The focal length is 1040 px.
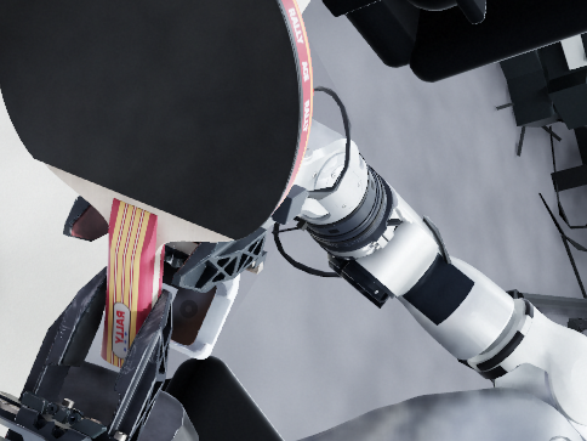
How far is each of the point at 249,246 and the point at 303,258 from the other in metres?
1.915

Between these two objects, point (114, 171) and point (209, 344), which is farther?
point (209, 344)

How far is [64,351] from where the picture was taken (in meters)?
0.500

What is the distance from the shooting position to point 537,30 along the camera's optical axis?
72.98 inches

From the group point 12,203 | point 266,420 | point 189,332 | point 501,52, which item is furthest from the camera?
point 501,52

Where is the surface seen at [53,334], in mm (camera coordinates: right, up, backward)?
(-117, -56, -509)

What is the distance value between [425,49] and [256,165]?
1.595 metres

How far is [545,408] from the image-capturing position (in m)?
0.779

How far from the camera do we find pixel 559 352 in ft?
2.622

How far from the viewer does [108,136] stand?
17.89 inches

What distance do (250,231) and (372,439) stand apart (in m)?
0.374

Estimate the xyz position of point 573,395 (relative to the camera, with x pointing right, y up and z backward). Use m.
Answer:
(0.212, -0.133, -0.788)

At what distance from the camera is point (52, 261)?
0.775 meters

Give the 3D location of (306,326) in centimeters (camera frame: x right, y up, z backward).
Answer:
(2.9, -24.1, -237.9)

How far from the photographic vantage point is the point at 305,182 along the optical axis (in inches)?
25.32

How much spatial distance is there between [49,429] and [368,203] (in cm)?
30.3

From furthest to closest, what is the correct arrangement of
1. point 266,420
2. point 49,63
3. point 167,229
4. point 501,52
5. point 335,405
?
point 335,405 → point 501,52 → point 266,420 → point 167,229 → point 49,63

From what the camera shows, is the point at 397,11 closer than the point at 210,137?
No

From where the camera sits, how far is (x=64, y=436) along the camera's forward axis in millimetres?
475

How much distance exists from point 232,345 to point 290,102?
1775mm

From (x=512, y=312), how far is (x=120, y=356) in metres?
0.377

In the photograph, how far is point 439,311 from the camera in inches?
31.27

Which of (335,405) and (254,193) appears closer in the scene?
(254,193)
